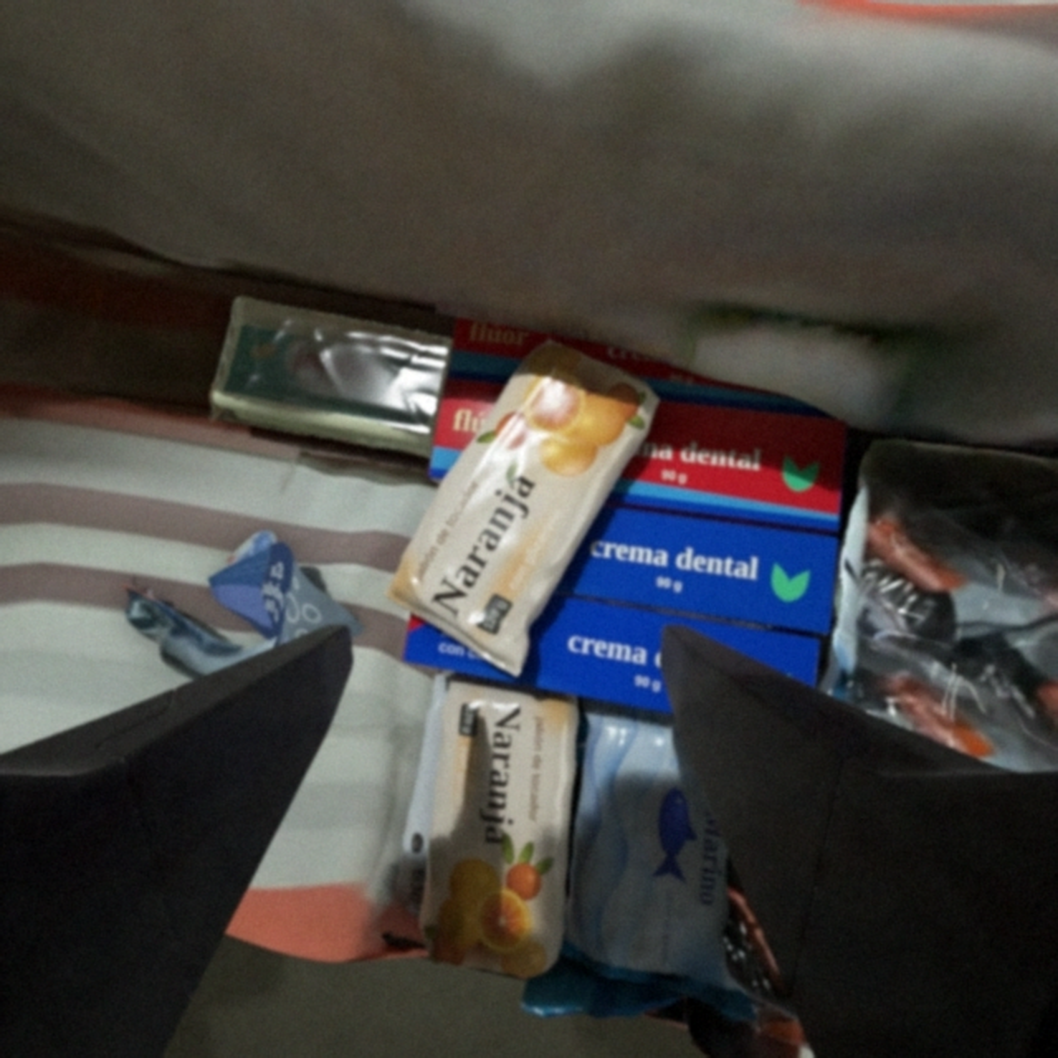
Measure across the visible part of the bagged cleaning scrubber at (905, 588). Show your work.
Real span ≈ 4.8 cm
Endpoints: (882, 631), (944, 517)
Span in pixels = √((944 - 882)² + (631 - 517)²) = 130 px
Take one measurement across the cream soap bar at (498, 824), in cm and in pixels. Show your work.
Real span ≈ 5.5 cm
Endpoints: (431, 818), (568, 831)
Span in pixels = √((568 - 431)² + (831 - 818)²) = 138 px
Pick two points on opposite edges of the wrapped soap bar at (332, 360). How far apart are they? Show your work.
Real span ≈ 6.1 cm
Endpoints: (318, 436), (341, 316)
Span in pixels = √((341 - 318)² + (436 - 316)²) = 122 px
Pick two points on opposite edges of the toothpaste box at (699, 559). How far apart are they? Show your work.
Real span ≈ 3.5 cm
Endpoints: (691, 613), (706, 520)
Span in pixels = √((706 - 691)² + (613 - 520)²) = 94 px
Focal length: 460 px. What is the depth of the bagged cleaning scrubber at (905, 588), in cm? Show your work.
Distance from the camera = focal length · real span / span in pixels = 460 · 4.8 / 130 = 17.0 cm
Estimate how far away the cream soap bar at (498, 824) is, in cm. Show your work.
Distance from the camera = focal length · real span / span in pixels = 460 · 5.5 / 138 = 18.3 cm
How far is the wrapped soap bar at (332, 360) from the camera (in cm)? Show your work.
Distance from the camera = focal length · real span / span in pixels = 460 · 6.1 / 122 = 23.0 cm
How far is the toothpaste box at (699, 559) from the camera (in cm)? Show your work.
Distance from the camera = focal length · real span / span in pixels = 460 · 3.5 / 94 = 17.1 cm
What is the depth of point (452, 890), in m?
0.179
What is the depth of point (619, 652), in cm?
17.1
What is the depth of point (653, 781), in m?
0.187
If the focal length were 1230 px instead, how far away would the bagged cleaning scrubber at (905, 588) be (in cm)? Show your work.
Distance from the camera = focal length · real span / span in pixels = 1230 · 4.8 / 130 = 45.4 cm
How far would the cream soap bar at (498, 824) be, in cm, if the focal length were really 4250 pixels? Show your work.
Distance from the camera = focal length · real span / span in pixels = 4250 · 5.5 / 138 = 169.4 cm
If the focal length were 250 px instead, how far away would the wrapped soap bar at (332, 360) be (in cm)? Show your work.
Distance from the camera = focal length · real span / span in pixels = 250 · 6.1 / 122 = 12.5 cm
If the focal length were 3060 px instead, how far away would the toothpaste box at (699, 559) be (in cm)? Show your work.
Distance from the camera = focal length · real span / span in pixels = 3060 · 3.5 / 94 = 113.9 cm
